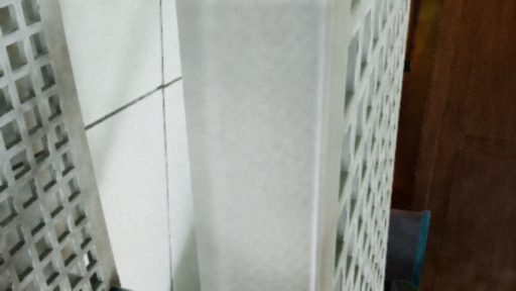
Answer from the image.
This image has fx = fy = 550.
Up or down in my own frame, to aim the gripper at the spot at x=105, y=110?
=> Down
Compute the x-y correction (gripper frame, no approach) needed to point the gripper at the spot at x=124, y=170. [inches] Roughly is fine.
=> 4 inches left; 8 inches down
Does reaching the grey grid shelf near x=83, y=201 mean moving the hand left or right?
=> Left
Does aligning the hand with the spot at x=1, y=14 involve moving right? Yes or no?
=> No
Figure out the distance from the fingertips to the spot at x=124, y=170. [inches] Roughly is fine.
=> 17 inches
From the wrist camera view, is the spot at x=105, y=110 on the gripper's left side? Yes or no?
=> Yes
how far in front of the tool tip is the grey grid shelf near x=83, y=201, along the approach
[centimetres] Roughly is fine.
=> 24 centimetres
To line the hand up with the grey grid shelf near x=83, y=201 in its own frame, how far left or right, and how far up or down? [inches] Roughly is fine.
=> 4 inches left; 5 inches down
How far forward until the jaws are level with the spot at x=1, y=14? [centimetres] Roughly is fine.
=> 27 centimetres
